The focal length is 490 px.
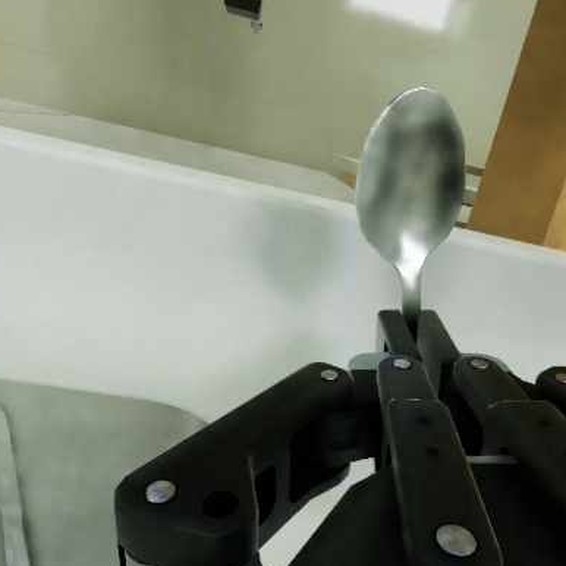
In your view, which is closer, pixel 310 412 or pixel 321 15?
pixel 310 412

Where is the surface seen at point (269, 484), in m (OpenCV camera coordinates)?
(-0.003, 0.041, 0.103)

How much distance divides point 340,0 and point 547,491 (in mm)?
1048

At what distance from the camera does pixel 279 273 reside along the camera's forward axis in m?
0.208

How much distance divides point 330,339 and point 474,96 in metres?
0.976

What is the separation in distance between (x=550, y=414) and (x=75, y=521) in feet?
1.346

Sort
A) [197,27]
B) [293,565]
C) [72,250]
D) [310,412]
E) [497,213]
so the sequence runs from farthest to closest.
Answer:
[197,27]
[497,213]
[72,250]
[310,412]
[293,565]

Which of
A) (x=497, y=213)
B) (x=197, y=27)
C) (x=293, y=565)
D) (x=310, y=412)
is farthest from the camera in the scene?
(x=197, y=27)

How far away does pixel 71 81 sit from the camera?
0.965 m

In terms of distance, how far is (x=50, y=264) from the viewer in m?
0.201

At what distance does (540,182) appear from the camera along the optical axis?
300 millimetres

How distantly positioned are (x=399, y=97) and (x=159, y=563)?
0.395ft

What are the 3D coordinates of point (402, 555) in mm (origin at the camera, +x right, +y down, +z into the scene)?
(17, 39, 71)

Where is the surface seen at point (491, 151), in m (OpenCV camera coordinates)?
(0.161, -0.101, 0.369)

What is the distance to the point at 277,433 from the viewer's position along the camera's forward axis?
0.098 metres

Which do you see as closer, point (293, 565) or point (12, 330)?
point (293, 565)

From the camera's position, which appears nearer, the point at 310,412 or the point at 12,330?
the point at 310,412

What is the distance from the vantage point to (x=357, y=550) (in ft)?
0.240

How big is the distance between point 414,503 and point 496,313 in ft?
0.551

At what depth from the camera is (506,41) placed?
0.981 metres

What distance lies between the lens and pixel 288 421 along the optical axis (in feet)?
0.329

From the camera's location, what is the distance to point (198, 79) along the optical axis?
97.5cm

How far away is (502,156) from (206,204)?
0.254m
